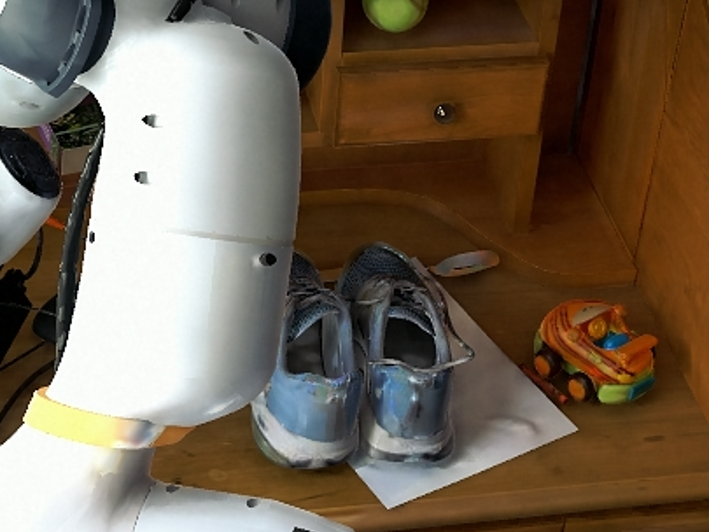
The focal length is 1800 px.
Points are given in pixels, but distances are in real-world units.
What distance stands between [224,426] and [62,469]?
72.3 cm

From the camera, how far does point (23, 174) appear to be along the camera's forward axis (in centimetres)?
133.5

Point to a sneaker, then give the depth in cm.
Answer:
[394,293], 164.9 cm

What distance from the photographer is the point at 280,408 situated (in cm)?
157.8

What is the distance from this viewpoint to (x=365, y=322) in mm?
1642

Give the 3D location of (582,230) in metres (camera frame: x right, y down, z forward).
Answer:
(0.238, -0.038, 1.892)

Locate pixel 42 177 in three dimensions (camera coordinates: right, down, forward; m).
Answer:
(-0.234, -0.066, 1.353)

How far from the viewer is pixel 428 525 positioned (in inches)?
62.53

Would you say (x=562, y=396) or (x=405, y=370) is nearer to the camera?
(x=405, y=370)

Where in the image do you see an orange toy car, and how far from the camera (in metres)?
(575,343), 1.699 metres

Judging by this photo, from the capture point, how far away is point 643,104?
5.886 ft

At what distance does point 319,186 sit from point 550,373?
0.36 m

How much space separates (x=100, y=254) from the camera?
934 mm

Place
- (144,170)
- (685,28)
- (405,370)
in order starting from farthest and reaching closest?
(685,28) → (405,370) → (144,170)

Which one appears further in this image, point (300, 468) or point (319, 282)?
point (319, 282)

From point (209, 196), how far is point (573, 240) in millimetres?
1008

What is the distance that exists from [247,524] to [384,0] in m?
0.86

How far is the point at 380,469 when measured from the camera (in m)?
1.61

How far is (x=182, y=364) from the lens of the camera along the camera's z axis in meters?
0.92

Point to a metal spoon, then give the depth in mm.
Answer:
[470, 261], 1860 mm
